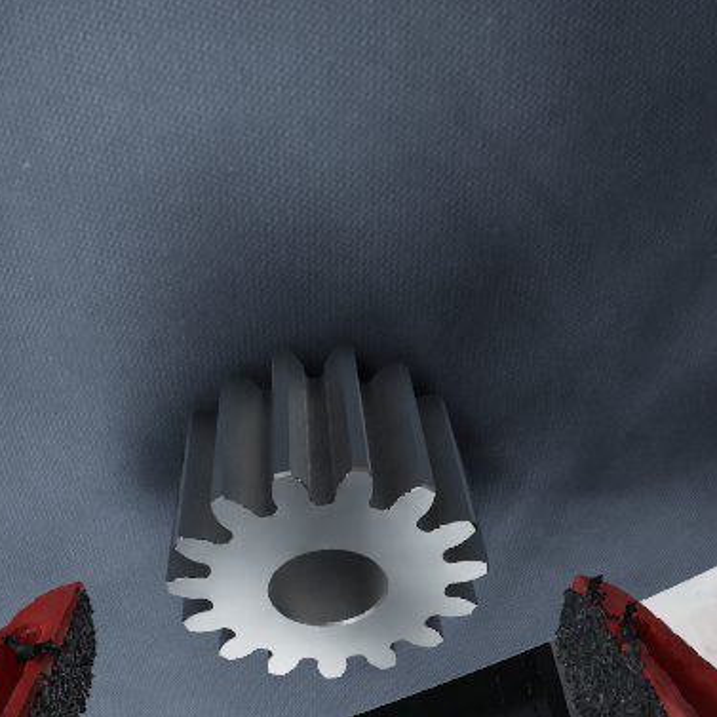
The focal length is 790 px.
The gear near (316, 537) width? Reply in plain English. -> I'd say 3.7 cm.
